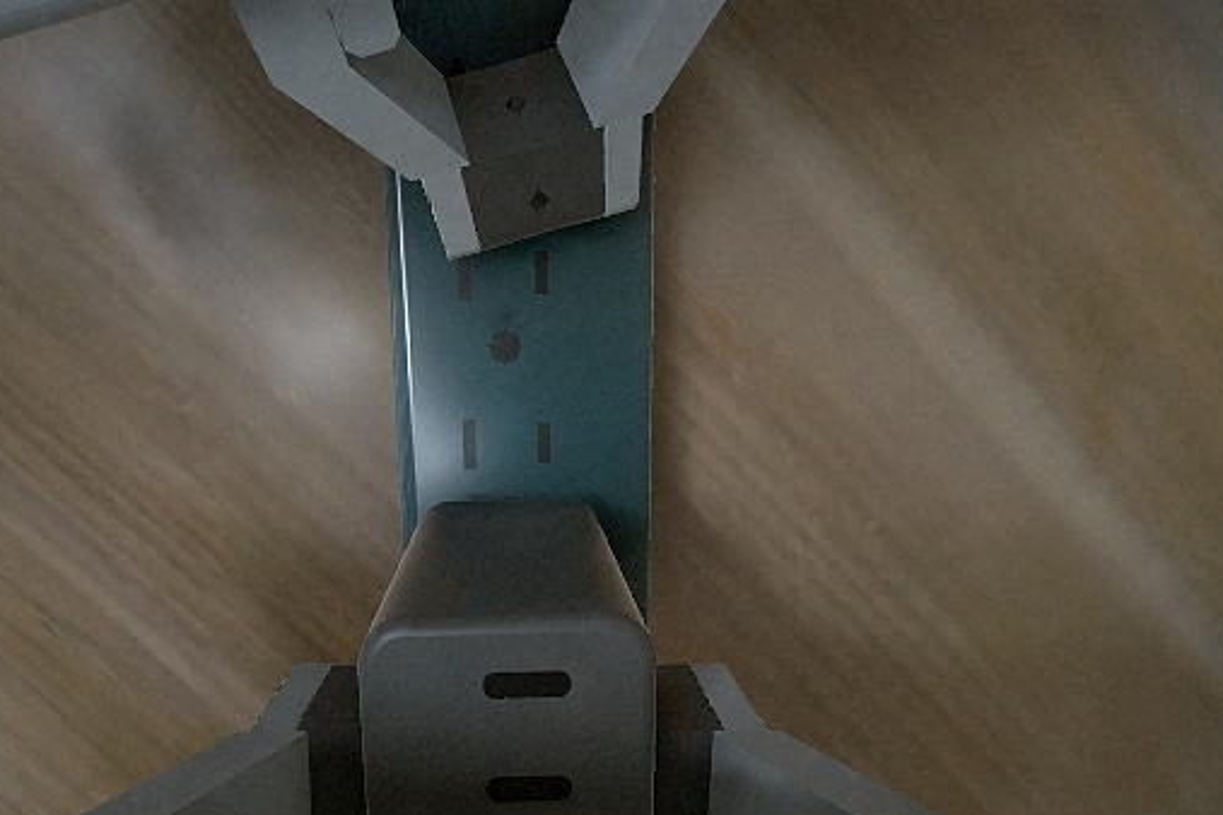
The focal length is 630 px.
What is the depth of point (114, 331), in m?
0.137
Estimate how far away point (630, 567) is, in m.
0.113
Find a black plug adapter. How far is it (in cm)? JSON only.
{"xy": [536, 726], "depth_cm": 6.3}
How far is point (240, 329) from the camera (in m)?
0.138
